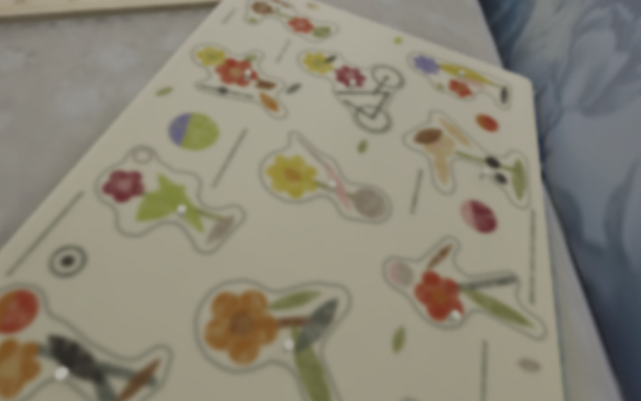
Query: Pick the farther one: the spot at pixel (50, 294) or the spot at pixel (313, 4).
Result: Of the spot at pixel (50, 294) and the spot at pixel (313, 4), the one farther from the camera is the spot at pixel (313, 4).
Query: Of the spot at pixel (344, 383) and the spot at pixel (398, 159), which is a longer way from the camera?
Result: Between the spot at pixel (344, 383) and the spot at pixel (398, 159), the more distant from the lens is the spot at pixel (398, 159).
Query: what is distance of the spot at pixel (207, 178) to the camera
[m]
Result: From the look of it, the spot at pixel (207, 178) is 0.217 meters from the camera.
Query: How far does the spot at pixel (353, 241) lie from the point of view of this shot, in m?
Result: The distance between the lens and the spot at pixel (353, 241) is 0.219 meters.
